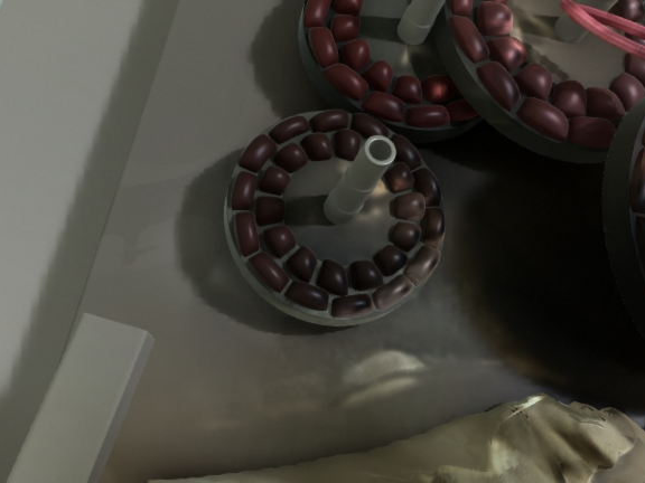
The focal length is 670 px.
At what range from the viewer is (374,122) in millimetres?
367

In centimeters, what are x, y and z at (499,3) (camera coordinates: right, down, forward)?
(10.0, -13.4, 37.5)

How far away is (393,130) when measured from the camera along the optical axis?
378mm

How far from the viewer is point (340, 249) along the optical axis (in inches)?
13.58

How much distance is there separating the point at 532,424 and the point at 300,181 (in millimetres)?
167

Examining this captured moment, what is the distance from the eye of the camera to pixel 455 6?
0.373m

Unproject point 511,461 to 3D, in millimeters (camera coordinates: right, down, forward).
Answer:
(83, 97, 293)

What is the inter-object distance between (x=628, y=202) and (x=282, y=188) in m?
0.164

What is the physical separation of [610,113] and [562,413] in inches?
6.69

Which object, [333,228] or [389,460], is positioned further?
[333,228]

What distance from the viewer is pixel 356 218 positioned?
1.158ft

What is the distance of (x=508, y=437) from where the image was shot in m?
0.305

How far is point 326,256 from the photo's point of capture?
0.342 meters

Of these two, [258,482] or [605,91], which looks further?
[605,91]

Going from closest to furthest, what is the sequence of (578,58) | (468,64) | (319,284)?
(319,284)
(468,64)
(578,58)

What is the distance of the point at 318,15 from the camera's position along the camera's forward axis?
0.381m

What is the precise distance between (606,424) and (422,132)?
18.0cm
